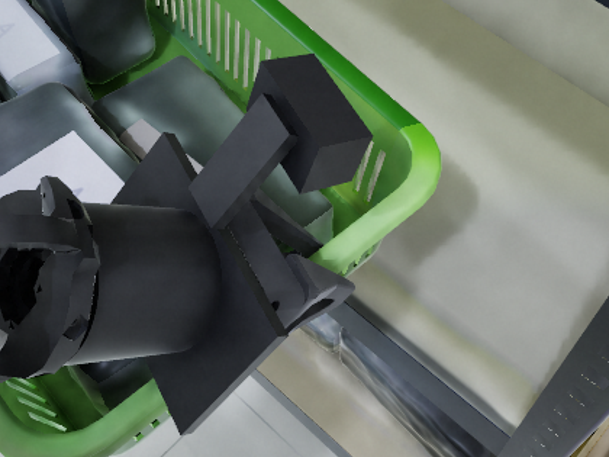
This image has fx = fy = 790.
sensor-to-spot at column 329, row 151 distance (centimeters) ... 26
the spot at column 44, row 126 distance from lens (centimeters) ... 44
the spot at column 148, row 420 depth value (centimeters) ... 35
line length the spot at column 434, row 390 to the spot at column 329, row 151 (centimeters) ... 37
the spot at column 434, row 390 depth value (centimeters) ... 59
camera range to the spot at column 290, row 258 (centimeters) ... 32
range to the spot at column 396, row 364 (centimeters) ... 61
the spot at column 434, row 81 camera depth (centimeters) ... 71
